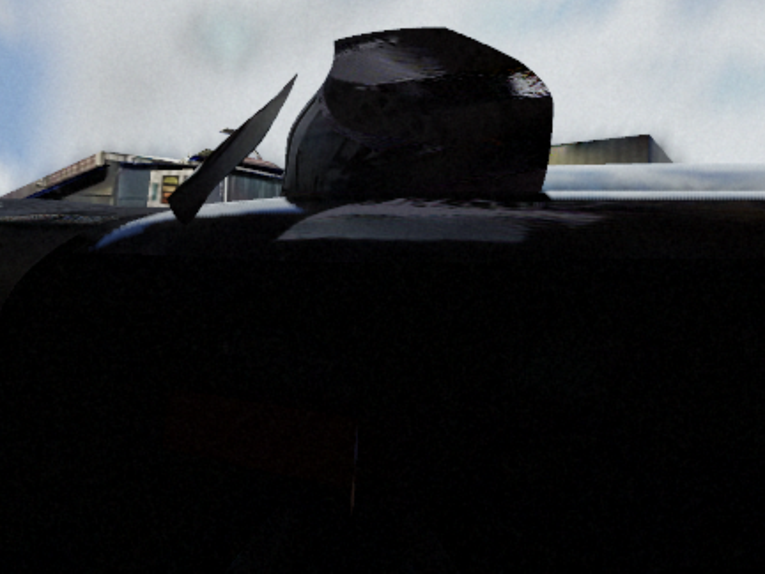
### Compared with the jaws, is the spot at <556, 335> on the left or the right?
Right

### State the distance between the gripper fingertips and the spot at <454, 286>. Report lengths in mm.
56 millimetres

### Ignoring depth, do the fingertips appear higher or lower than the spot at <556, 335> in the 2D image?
Lower

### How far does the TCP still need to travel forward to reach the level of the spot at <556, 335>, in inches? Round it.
1 inch

